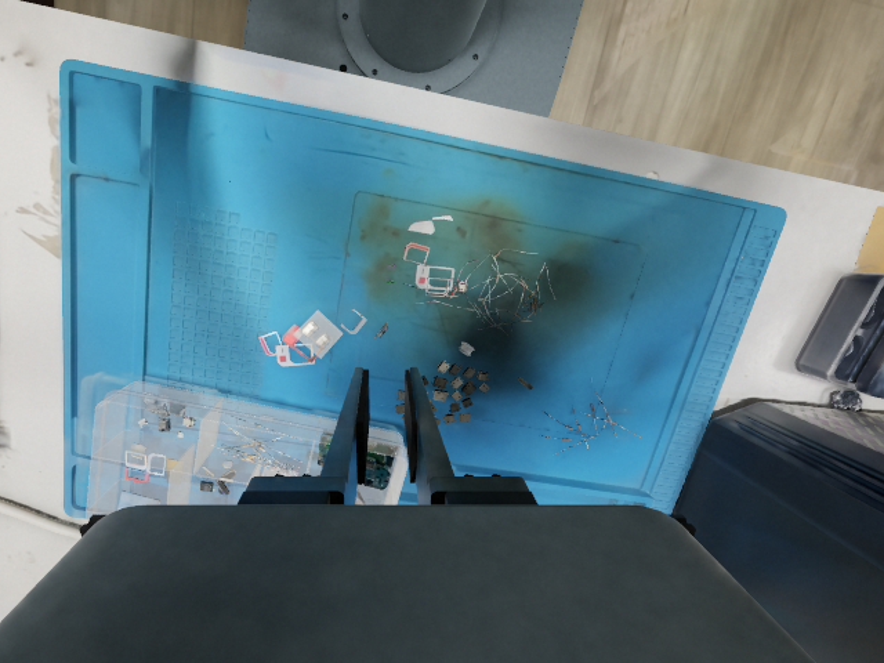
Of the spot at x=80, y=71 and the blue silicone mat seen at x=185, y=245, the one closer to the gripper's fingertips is the blue silicone mat seen at x=185, y=245.
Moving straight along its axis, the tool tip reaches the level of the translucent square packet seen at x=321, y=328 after six centimetres.
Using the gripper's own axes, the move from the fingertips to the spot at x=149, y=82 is thirteen centimetres left, sixteen centimetres up and seven centimetres forward.
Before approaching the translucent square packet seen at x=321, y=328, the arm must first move four centimetres left and two centimetres up.
